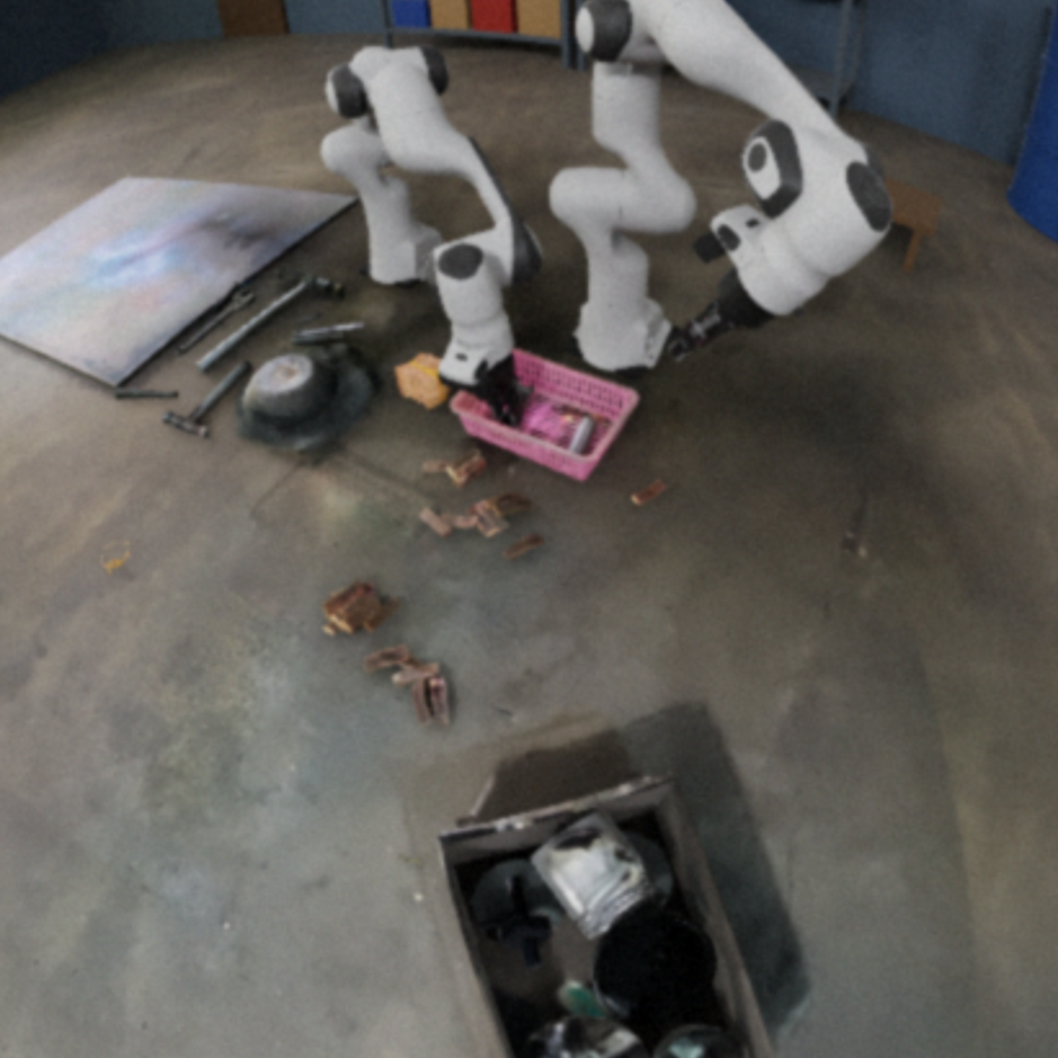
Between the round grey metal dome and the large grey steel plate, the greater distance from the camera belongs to the large grey steel plate.
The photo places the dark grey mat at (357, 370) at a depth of 4 feet.
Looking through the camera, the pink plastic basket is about 4 feet away.
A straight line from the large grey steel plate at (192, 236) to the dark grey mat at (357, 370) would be 3 feet long.
